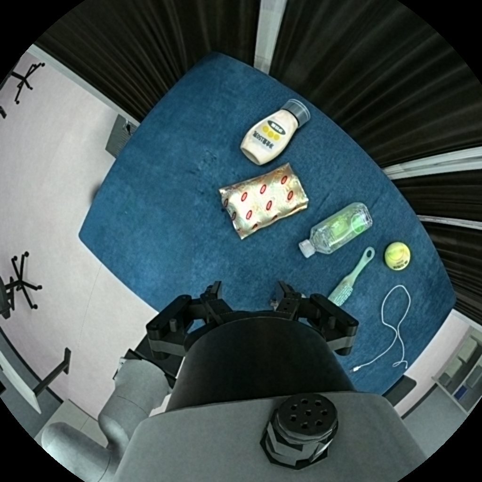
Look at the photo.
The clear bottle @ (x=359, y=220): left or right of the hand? Right.
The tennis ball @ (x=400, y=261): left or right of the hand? Right.
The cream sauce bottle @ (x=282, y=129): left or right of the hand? Right.
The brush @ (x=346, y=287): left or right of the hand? Right.
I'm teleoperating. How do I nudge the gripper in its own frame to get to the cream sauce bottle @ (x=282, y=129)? Right: 0.065 m, then up: 0.235 m, then forward: 0.141 m.
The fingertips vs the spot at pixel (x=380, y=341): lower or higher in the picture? Higher.
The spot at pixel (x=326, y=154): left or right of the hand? Right.
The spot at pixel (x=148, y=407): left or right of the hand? Left.
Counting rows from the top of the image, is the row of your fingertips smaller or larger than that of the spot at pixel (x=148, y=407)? Smaller.
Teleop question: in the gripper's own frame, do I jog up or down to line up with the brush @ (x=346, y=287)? Down.
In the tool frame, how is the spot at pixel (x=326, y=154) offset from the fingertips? Right: 0.172 m, then up: 0.211 m, then forward: 0.188 m.
